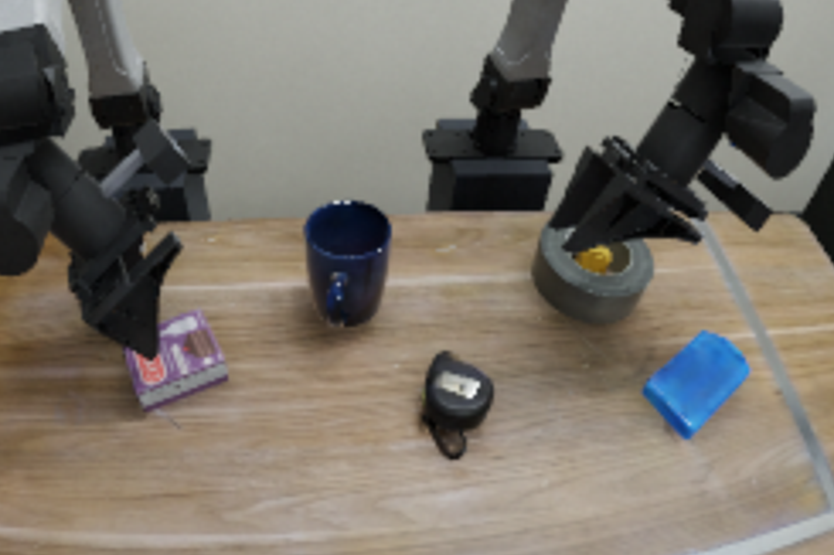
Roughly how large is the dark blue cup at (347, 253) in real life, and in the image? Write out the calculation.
Real size ≈ 12.2 cm
Edges: (347, 201), (347, 326)
Size in pixels = 326 − 201 = 125 px
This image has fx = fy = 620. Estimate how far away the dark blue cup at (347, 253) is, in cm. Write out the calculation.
Depth = focal length × real size ÷ size in pixels = 620 × 12.2 ÷ 125 = 60.5 cm
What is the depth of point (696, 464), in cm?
53.9
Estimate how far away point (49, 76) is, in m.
0.38
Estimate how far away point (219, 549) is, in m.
0.47
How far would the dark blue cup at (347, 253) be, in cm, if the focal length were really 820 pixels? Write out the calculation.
Depth = focal length × real size ÷ size in pixels = 820 × 12.2 ÷ 125 = 80.0 cm
